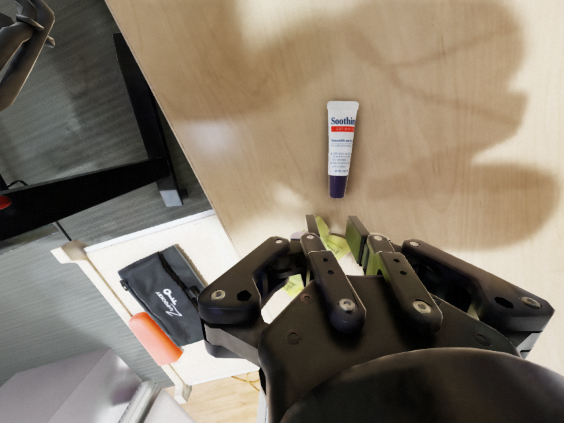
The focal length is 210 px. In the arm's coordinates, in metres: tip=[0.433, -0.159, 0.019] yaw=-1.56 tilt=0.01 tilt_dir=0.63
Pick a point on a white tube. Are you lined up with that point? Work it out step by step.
White tube: pixel (345, 117)
Spot straight below the gripper: (321, 205)
Offset right in the picture ~ 0.014 m
Offset up in the picture ~ 0.084 m
Picture right, in the arm's axes = (cos(yaw), sin(yaw)) = (cos(-1.56), sin(-1.56)) = (0.011, -1.000)
Picture up, in the arm's axes = (-sin(yaw), cos(yaw)) = (1.000, 0.011)
Move = offset right * picture right + offset up * picture up = 0.014 * (0.011, -1.000) + 0.084 * (1.000, 0.011) = (0.084, -0.013) m
New position = tip + move = (0.433, -0.159) + (0.084, -0.013) = (0.517, -0.172) m
Distance to move = sqrt(0.084**2 + (-0.013)**2) = 0.085 m
Lined up (within 0.02 m)? 0.085 >= 0.02, so no
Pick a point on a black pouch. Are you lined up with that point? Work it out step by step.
Black pouch: pixel (176, 285)
Spot straight below the gripper: (321, 205)
Offset right in the picture ~ -0.207 m
Offset up in the picture ~ -0.157 m
Picture right, in the arm's axes = (cos(yaw), sin(yaw)) = (cos(-1.56), sin(-1.56)) = (0.011, -1.000)
Picture up, in the arm's axes = (-sin(yaw), cos(yaw)) = (1.000, 0.011)
Move = offset right * picture right + offset up * picture up = -0.207 * (0.011, -1.000) + (-0.157) * (1.000, 0.011) = (-0.159, 0.205) m
New position = tip + move = (0.433, -0.159) + (-0.159, 0.205) = (0.274, 0.046) m
Distance to move = sqrt((-0.159)**2 + 0.205**2) = 0.259 m
Lined up (within 0.02 m)? 0.259 >= 0.02, so no
